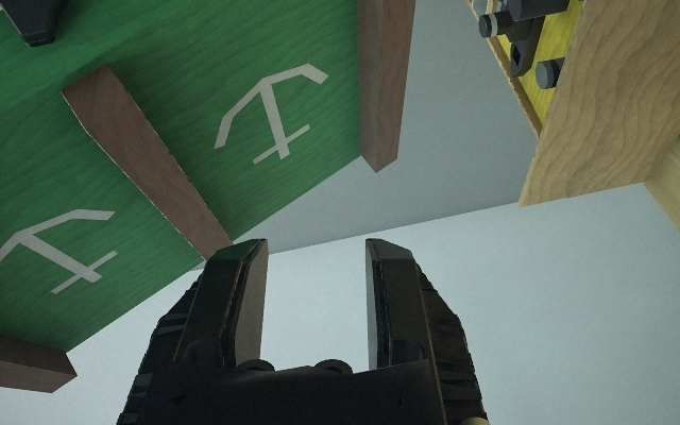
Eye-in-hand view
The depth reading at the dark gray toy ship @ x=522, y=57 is 292mm.
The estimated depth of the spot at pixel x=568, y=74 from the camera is 210mm.
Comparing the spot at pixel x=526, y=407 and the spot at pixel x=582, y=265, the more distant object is the spot at pixel x=582, y=265.
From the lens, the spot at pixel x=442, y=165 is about 1170mm away.
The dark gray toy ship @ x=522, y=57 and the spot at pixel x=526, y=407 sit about 843mm from each other.
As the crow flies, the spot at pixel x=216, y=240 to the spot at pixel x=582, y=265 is 1064mm.
